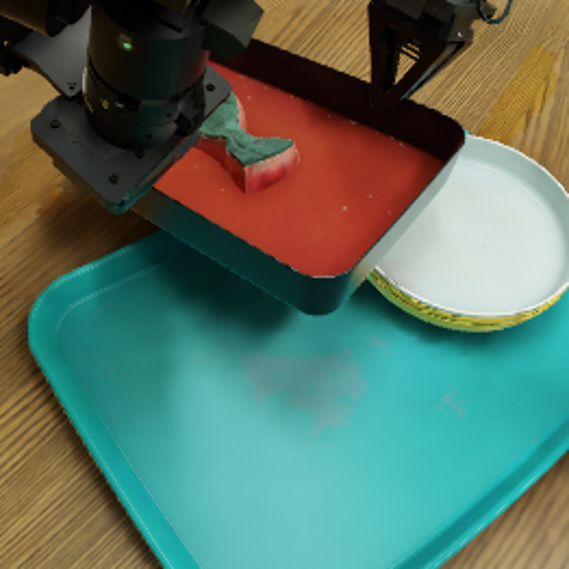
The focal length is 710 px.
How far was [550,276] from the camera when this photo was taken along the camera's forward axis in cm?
51.1

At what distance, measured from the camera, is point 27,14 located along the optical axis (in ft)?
0.906

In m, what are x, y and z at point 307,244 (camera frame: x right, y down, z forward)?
(0.015, -0.026, 0.457)

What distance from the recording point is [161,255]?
0.515m

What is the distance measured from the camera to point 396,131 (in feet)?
1.713

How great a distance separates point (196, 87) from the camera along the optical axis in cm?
32.6

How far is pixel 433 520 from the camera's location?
410 mm

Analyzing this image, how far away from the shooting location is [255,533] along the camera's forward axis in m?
0.399

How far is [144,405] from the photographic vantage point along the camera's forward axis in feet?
1.456

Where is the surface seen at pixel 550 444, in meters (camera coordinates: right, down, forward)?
(0.172, 0.107, 0.436)

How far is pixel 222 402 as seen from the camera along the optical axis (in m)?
0.450
